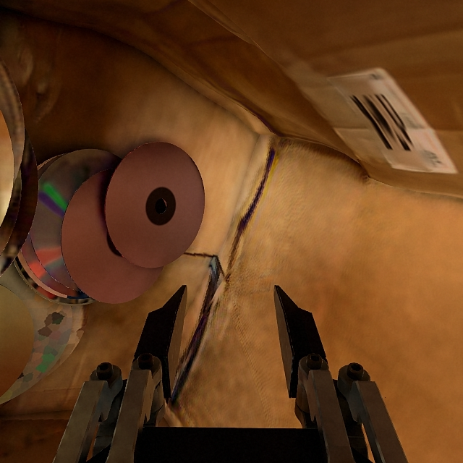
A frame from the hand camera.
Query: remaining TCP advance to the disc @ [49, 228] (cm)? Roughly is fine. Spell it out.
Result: Ten centimetres
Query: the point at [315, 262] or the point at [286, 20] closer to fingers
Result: The point at [286, 20]
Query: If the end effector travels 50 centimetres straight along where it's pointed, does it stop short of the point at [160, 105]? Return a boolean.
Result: False
